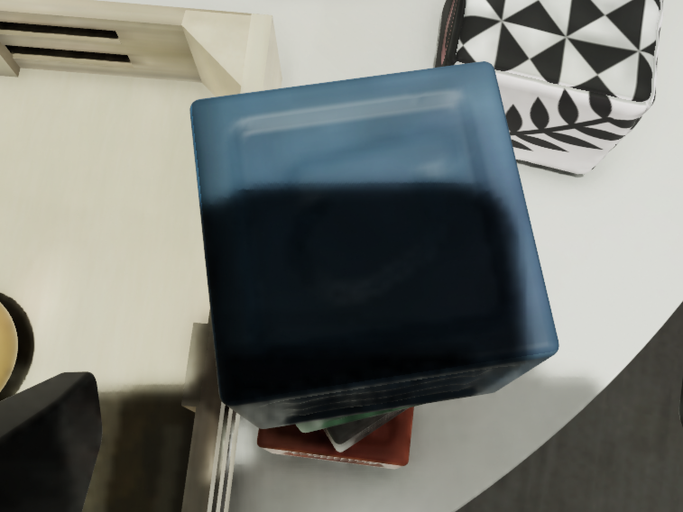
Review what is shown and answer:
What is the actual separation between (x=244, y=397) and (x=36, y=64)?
11.75 inches

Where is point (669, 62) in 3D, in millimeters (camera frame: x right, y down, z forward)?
(158, -93, 376)

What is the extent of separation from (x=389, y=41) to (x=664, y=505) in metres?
0.841

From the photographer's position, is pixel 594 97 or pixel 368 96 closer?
pixel 368 96

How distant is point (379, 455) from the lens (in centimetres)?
27.3

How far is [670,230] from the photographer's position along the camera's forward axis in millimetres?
352

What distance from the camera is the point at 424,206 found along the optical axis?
0.129m

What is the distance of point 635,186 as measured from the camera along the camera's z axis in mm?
358

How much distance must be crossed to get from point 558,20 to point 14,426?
0.257m

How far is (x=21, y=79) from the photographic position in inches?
14.56

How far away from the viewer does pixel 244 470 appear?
0.324 metres

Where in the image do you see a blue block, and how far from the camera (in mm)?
(349, 225), 128 mm

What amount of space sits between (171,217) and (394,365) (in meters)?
0.246

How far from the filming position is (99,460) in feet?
1.056

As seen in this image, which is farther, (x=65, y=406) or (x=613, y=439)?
(x=613, y=439)

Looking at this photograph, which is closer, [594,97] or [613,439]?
[594,97]

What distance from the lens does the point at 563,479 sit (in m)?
1.008

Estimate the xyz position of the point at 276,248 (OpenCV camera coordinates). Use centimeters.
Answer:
(-1.0, -0.1, 12.8)
